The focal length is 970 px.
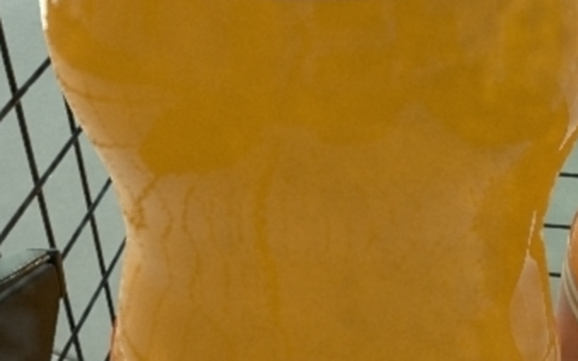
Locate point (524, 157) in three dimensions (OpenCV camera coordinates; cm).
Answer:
(2.2, -0.2, 9.2)

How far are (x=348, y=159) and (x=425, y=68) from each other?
1.0 cm

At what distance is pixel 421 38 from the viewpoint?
3.21 inches

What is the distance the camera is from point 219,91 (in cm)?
8.4

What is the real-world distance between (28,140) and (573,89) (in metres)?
0.07

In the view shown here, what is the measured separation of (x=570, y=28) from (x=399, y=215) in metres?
0.02

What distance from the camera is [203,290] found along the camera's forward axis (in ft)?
0.35

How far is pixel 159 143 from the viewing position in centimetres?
9.1

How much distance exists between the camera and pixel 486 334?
110 mm

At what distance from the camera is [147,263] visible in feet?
0.37

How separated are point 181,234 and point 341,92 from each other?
0.092ft

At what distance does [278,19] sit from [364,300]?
3.4cm

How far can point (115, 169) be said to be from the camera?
0.336ft

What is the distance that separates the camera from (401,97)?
3.26 inches

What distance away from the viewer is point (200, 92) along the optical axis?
0.09 metres

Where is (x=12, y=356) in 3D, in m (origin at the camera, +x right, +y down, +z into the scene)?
(-0.025, 0.016, 0.087)

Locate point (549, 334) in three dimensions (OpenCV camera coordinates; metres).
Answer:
(0.034, 0.020, 0.125)
